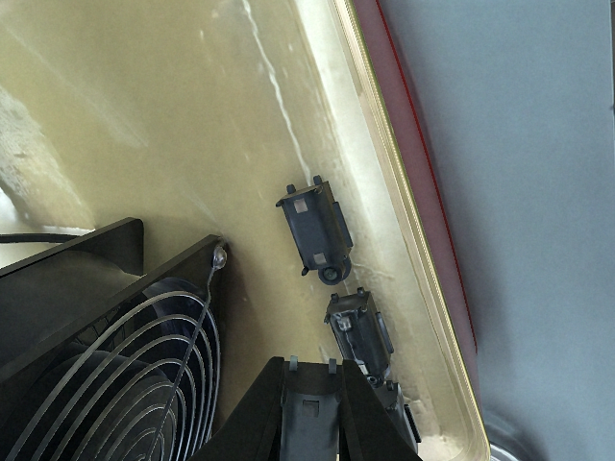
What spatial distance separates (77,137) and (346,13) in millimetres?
109

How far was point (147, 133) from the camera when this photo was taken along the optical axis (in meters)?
0.158

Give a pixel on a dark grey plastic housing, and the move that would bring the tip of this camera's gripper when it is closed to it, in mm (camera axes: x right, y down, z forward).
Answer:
[354, 343], offset (14, 2, 39)

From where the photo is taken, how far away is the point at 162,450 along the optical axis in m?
0.140

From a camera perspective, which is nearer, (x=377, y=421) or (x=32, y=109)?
(x=377, y=421)

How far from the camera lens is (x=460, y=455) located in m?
0.167

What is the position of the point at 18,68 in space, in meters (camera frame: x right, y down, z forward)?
(-0.107, -0.060, 0.163)

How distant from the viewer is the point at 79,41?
0.154 m

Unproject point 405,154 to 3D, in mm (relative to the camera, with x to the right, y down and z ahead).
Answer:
(33, -26, 149)

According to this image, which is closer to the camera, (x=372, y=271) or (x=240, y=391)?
(x=372, y=271)

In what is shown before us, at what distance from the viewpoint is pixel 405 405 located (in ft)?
0.525

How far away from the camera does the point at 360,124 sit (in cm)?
14.0

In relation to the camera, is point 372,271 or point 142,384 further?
point 372,271

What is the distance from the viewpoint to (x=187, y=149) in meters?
0.156

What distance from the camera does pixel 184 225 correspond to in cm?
16.6

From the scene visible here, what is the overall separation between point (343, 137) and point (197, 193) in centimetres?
5.8

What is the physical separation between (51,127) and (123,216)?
43 mm

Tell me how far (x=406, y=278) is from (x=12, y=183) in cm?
16.1
